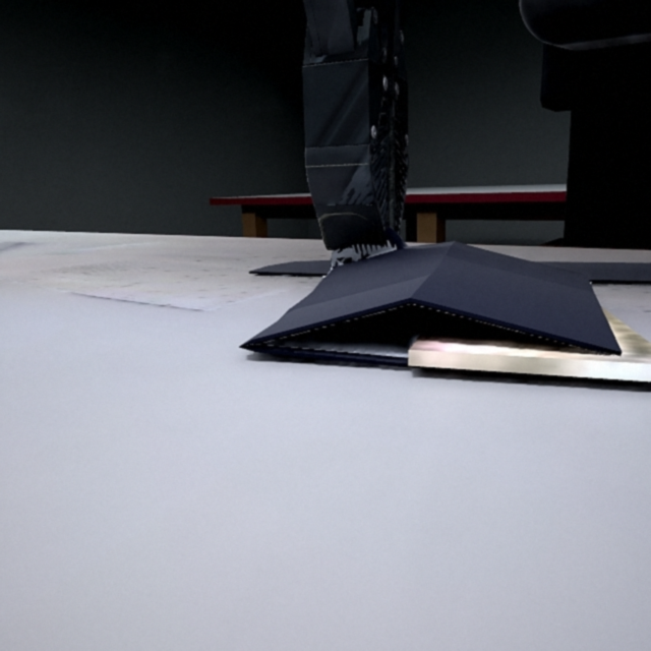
- distance camera the dark navy folded sheet located at (396, 284)
A. 18.0 centimeters B. 8.6 centimeters
- A.
- Out of the spot at (406, 283) and the spot at (312, 105), which is closer in?
A. the spot at (406, 283) B. the spot at (312, 105)
- A.
- How far is the spot at (389, 386) from me, looking through this camera?
A. 14.2 centimeters B. 9.3 centimeters
- A.
- Looking at this photo, what's the depth of the spot at (387, 337)?
A. 17.2 centimeters B. 9.0 centimeters C. 4.8 centimeters
- A.
- In this picture, how far from the camera is the spot at (475, 311)?
A. 14.5 centimeters B. 39.1 centimeters C. 23.8 centimeters
- A.
- depth of the spot at (355, 487)
A. 18.5 centimeters B. 69.6 centimeters C. 9.5 centimeters D. 35.8 centimeters
- C.
